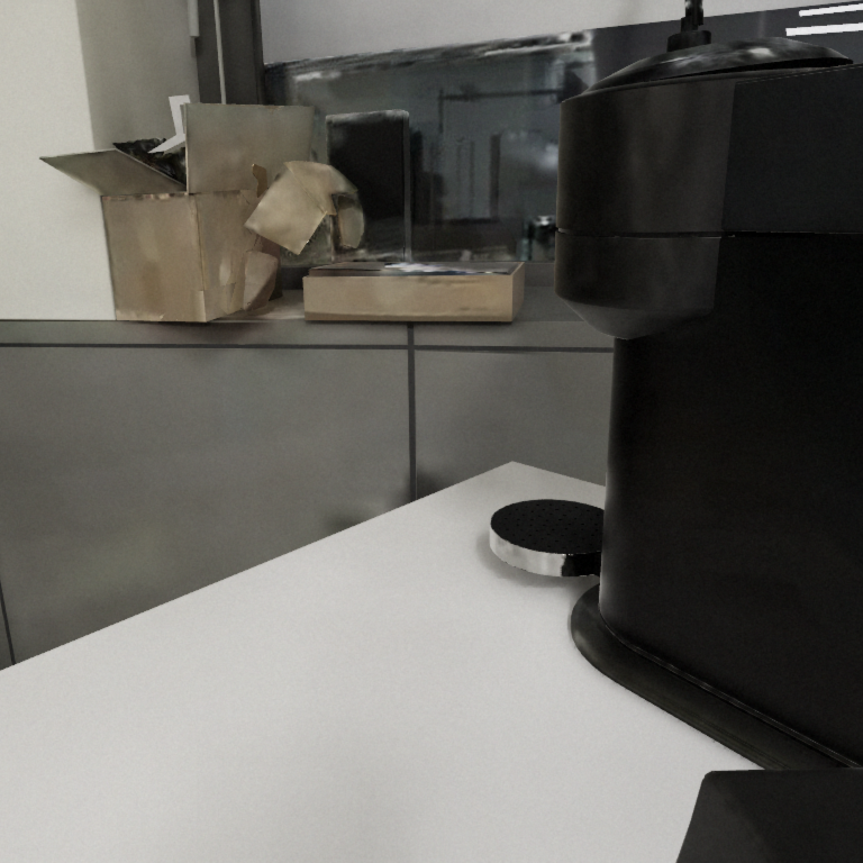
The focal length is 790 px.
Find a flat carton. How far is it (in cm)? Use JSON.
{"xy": [426, 293], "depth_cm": 120.0}
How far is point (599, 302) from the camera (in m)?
0.382
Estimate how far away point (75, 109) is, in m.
1.304
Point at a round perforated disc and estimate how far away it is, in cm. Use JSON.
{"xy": [501, 548], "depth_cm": 52.0}
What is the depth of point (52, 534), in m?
1.601
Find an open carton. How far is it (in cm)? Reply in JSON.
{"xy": [199, 238], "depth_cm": 128.8}
